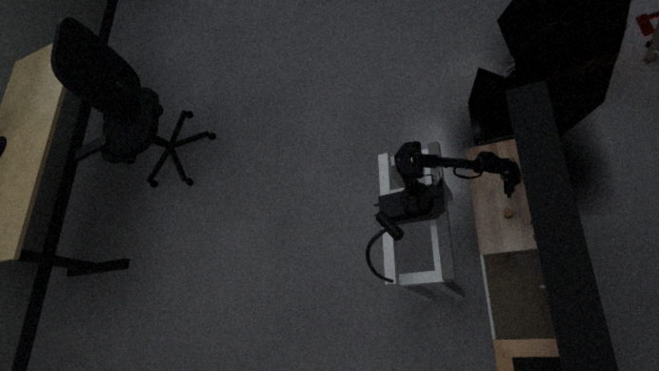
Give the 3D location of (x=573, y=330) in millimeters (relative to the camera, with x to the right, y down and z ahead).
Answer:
(496, 292, 780)

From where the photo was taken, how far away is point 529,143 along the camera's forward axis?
0.943m

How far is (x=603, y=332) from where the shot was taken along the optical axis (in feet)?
2.483

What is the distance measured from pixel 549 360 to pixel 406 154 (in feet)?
2.354

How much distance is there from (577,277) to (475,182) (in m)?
0.606

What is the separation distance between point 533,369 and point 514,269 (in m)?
0.288

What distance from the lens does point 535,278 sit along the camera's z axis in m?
1.194

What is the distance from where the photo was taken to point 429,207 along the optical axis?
53.74 inches

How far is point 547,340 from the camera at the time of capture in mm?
1128

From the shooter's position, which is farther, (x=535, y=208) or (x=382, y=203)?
(x=382, y=203)

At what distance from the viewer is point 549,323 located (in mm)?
1138

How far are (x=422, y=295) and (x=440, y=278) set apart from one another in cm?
33.4

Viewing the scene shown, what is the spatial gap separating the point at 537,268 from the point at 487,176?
0.344 metres

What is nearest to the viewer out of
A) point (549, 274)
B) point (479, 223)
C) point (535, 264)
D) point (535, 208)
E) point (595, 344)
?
point (595, 344)

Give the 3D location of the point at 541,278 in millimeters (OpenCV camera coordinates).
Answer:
(654, 283, 1188)

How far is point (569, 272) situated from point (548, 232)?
0.305ft

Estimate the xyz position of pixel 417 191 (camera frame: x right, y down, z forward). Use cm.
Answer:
(29.7, 1.9, 130.3)

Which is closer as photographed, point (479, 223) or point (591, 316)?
point (591, 316)

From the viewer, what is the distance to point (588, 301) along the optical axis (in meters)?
0.785

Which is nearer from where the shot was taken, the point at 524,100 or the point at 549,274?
the point at 549,274

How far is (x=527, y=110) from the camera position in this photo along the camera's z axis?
0.973m

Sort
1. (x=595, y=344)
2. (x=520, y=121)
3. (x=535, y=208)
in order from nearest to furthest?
1. (x=595, y=344)
2. (x=535, y=208)
3. (x=520, y=121)

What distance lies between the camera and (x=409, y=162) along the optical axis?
107.5 centimetres
